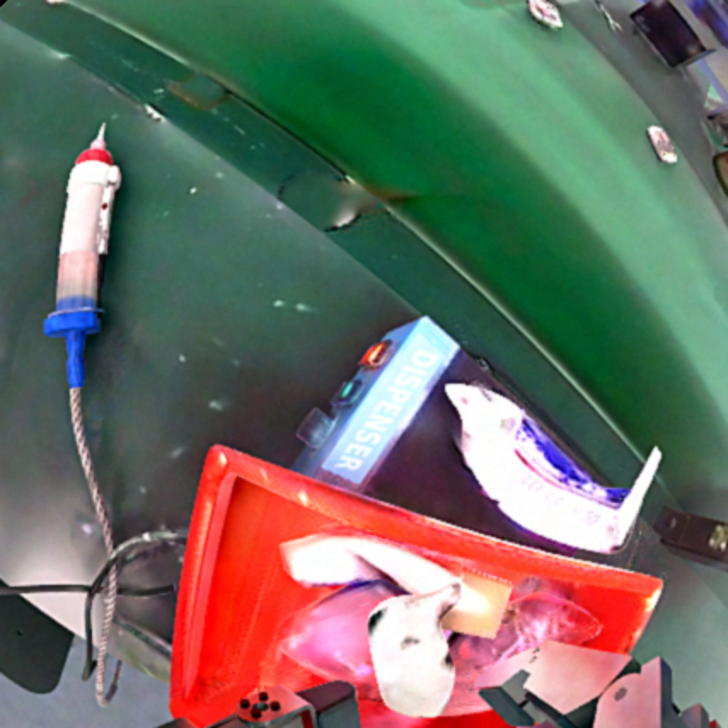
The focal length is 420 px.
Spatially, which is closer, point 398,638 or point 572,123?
point 398,638

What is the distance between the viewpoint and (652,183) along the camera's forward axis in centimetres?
38.2

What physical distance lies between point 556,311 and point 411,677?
294mm

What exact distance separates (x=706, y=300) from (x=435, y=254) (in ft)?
1.30

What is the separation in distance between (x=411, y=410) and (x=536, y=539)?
0.12 meters

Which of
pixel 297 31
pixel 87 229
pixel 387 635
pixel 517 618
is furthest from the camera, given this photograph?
pixel 297 31

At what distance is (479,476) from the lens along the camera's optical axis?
195 mm

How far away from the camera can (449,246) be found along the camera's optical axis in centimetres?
29.7

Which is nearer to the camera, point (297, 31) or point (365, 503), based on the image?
point (365, 503)

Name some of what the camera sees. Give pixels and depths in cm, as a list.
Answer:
- glue dispenser syringe (79, 309): 19.8 cm
- braided cord (94, 481): 20.4 cm
- white crumpled tissue (403, 670): 14.1 cm

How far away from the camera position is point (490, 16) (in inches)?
13.18

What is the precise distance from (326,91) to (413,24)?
0.13 meters

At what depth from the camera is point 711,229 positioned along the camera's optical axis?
1.384 feet

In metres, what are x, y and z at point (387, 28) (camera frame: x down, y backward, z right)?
(-0.312, -0.299, 0.005)

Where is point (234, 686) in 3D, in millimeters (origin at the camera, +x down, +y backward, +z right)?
(157, -159, -74)

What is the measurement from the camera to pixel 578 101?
0.36m

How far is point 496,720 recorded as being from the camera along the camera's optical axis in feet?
0.59

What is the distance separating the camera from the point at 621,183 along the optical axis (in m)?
0.36
